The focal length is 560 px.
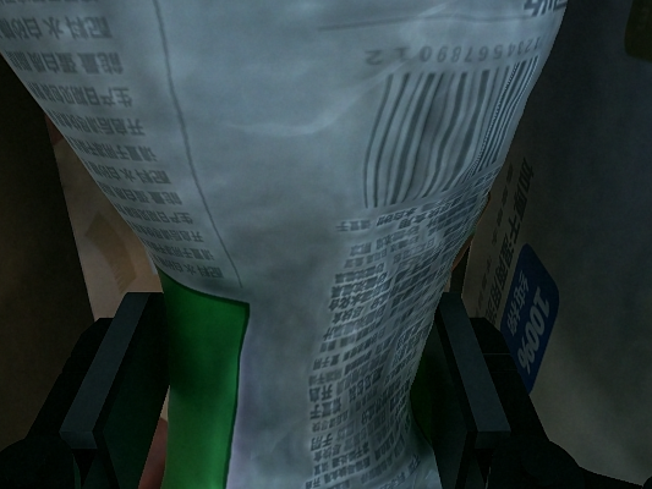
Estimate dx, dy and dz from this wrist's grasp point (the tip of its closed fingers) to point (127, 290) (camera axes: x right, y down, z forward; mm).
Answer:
(-44, -7, 26)

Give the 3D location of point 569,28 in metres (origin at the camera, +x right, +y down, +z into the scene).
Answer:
(0.048, -0.043, 0.114)

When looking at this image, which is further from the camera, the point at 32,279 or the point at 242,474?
the point at 32,279

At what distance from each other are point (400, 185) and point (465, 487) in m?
0.050

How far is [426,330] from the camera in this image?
0.095 metres

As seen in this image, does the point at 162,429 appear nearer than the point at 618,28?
No

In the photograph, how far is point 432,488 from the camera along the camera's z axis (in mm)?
121

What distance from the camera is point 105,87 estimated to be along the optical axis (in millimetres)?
75

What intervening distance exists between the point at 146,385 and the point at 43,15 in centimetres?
6.5

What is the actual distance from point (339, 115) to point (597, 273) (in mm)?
60

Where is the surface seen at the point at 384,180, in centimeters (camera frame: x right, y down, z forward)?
(0.8, -0.9, 7.9)

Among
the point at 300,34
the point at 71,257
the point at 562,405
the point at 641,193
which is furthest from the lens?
the point at 71,257

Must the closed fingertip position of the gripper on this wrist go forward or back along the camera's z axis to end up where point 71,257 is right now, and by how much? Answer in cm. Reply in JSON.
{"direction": "forward", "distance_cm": 4.0}

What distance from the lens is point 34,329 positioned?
0.140 m

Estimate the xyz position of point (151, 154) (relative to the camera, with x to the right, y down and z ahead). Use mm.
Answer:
(-25, -13, 80)

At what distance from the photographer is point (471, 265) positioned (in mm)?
185

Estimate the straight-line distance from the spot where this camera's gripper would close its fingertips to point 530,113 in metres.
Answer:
0.076

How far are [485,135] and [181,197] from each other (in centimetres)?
4.5

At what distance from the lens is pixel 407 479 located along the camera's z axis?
107mm

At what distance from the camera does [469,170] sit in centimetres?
8.3

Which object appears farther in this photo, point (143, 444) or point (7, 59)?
point (143, 444)

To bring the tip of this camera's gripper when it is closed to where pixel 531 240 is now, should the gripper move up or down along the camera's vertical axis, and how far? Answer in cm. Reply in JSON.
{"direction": "up", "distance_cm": 2.0}

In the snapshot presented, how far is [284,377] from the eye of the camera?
3.84 inches

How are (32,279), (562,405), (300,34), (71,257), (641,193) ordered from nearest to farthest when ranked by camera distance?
1. (300,34)
2. (641,193)
3. (562,405)
4. (32,279)
5. (71,257)

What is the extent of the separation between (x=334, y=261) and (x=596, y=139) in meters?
0.054

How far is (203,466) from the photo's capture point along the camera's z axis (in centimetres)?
11.0

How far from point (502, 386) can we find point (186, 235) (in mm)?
59
